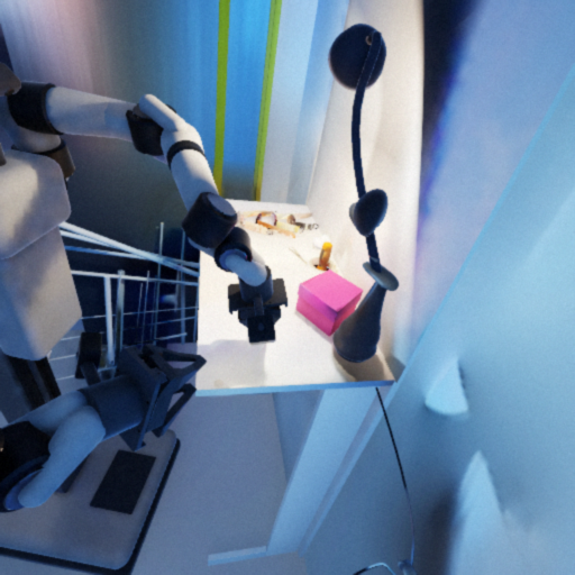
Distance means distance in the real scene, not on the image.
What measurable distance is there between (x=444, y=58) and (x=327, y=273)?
43.6cm

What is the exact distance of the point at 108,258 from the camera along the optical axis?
1625 millimetres

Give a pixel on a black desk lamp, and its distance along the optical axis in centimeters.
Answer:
[361,328], 62.2 centimeters

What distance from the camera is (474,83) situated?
1.559 ft

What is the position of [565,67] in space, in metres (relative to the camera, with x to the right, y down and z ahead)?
(0.287, -0.226, 0.354)

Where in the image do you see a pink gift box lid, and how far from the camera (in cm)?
[340,298], 71.7 cm

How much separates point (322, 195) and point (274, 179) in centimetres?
63.7

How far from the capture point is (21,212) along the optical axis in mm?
584

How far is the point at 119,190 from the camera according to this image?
1440mm

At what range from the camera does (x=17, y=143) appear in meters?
0.659

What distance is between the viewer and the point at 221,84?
4.154ft

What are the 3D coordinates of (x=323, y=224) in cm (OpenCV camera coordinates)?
(11.4, -19.8, 107.3)

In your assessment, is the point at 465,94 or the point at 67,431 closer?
the point at 67,431

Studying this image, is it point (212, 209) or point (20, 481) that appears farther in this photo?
point (212, 209)

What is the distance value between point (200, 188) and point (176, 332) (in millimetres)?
1625

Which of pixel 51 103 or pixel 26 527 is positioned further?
pixel 26 527

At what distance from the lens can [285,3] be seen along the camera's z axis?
1.256 metres

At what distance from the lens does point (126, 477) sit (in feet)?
4.126

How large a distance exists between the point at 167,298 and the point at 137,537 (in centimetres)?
103.8
